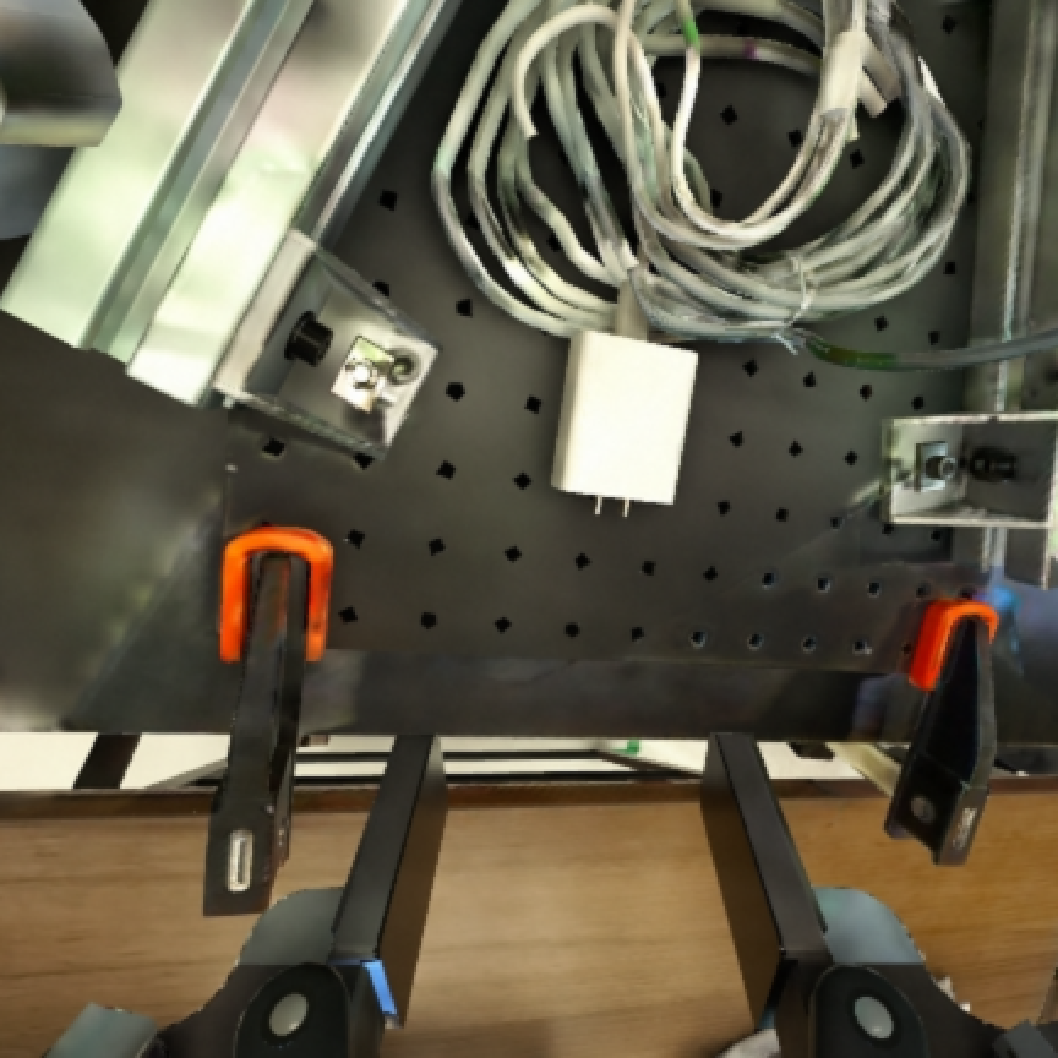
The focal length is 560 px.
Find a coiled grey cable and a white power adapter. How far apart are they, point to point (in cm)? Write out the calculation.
Coiled grey cable: pixel (841, 255), depth ~ 17.9 cm
White power adapter: pixel (630, 402), depth ~ 17.0 cm
Difference in the image plane ~ 8.4 cm
Depth difference = 17.9 - 17.0 = 0.9 cm
Straight-line distance = sqrt(difference in the image plane**2 + depth difference**2) = sqrt(8.4**2 + 0.9**2) = 8.4 cm
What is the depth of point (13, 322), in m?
0.155
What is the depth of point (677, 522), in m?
0.203
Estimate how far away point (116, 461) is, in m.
0.167
